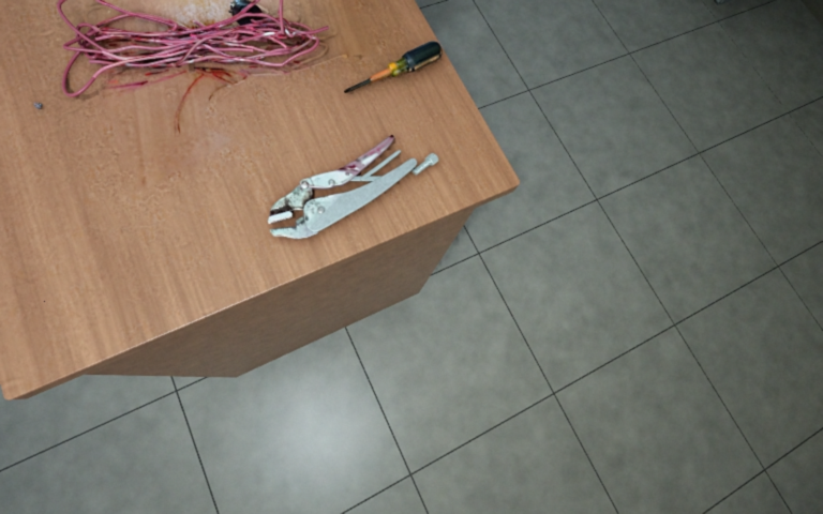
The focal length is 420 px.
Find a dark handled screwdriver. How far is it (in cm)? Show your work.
Pixel: (429, 50)
Opposite edges: (354, 89), (441, 46)
Size in pixels = sqrt((441 - 354)^2 + (89 - 46)^2) = 97 px
Actual size: about 12.9 cm
Distance from the camera = focal length * actual size / size in pixels = 420 * 12.9 / 97 = 55.9 cm
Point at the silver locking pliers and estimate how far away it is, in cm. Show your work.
Pixel: (299, 197)
Opposite edges: (338, 168), (361, 206)
Size in pixels = sqrt((361 - 338)^2 + (206 - 168)^2) = 44 px
Actual size: about 5.5 cm
Distance from the camera = focal length * actual size / size in pixels = 420 * 5.5 / 44 = 52.5 cm
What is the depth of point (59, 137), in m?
0.486
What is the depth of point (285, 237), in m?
0.483
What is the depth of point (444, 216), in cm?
51.5
